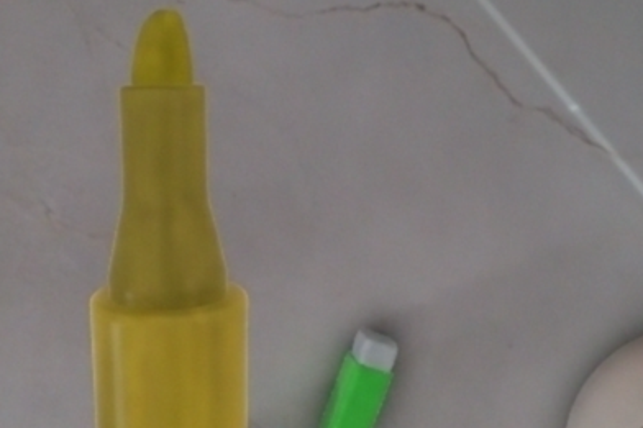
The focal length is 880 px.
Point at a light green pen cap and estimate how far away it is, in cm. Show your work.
Pixel: (342, 423)
Edges: (330, 398), (377, 416)
Size in the image = √((377 − 330)² + (416 − 398)²) = 50 px
True size ≈ 1.4 cm
Depth = focal length × true size ÷ size in the image = 880 × 1.4 ÷ 50 = 24.6 cm
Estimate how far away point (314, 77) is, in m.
0.24
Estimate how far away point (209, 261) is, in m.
0.08
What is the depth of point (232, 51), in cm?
23.3
